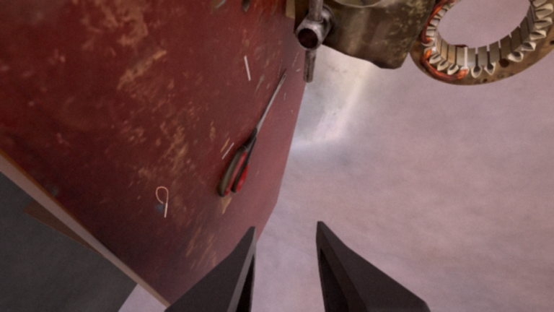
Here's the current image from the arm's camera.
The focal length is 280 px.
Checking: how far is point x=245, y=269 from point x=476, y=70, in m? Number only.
0.376
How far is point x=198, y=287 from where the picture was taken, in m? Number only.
0.094
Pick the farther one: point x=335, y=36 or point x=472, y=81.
point x=472, y=81
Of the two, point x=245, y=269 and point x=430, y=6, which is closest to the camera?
point x=245, y=269
